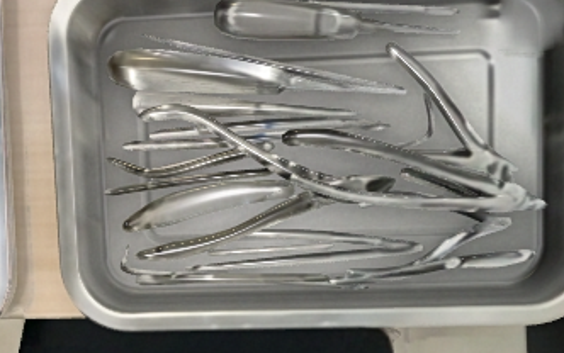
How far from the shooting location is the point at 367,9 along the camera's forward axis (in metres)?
0.277

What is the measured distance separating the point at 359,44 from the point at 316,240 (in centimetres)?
12.6

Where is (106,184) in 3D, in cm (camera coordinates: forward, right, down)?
(26.1, -11.7, 0.5)

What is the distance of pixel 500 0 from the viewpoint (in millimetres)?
292

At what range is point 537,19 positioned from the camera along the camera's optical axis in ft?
0.967

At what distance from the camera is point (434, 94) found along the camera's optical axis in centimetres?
27.8

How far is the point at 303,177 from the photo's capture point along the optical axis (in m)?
0.253

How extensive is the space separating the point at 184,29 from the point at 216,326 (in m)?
0.187

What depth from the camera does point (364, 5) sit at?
0.907 feet

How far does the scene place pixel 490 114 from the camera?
291 millimetres

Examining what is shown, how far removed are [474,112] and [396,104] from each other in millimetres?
48

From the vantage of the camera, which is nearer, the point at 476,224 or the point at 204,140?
the point at 204,140

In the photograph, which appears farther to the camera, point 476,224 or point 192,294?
point 476,224

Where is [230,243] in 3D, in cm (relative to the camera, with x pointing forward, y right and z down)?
(27.1, -3.6, 4.4)

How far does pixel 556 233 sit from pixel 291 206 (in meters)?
0.161

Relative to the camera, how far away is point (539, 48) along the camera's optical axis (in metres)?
0.295
